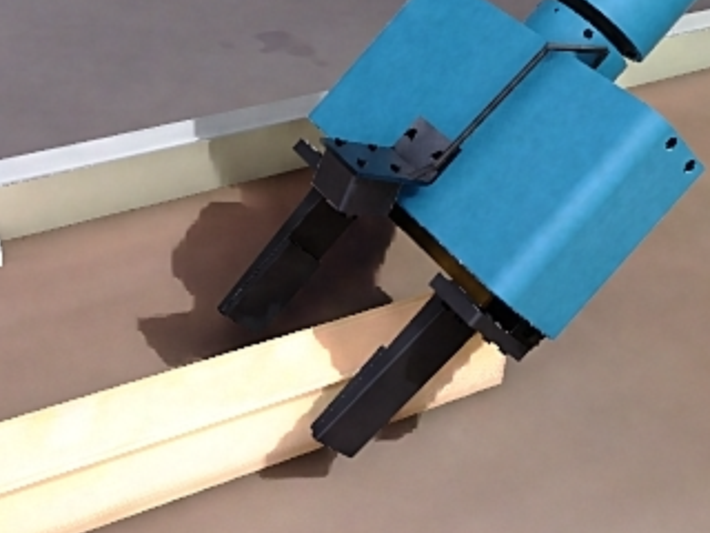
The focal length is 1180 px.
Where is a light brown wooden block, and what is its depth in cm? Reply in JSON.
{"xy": [94, 471], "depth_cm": 41.3}
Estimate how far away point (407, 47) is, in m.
0.48
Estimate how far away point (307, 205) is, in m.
0.49
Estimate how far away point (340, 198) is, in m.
0.42
